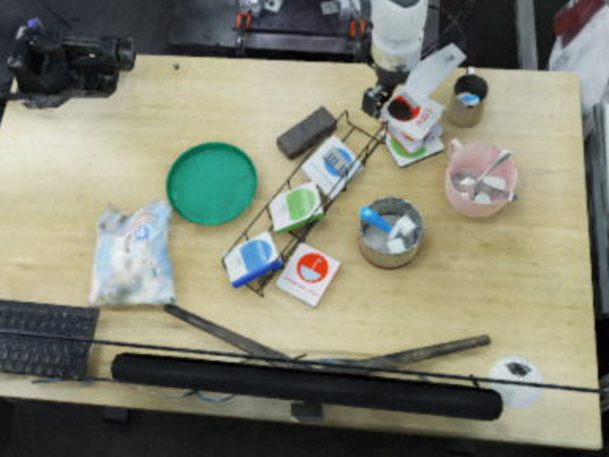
[request] What is the width of the green plate at (x=195, y=179)?
[reply] 18 cm
[request] What depth does the camera see the long black bar at (x=260, y=381) at?
[reply] 89 cm
[request] Guess how far the black mechanical stand at (x=109, y=57) is from the lens.
[reply] 145 cm
[request] How far is the dark grey block at (x=290, y=143) from me, looking through this camera?
[reply] 143 cm
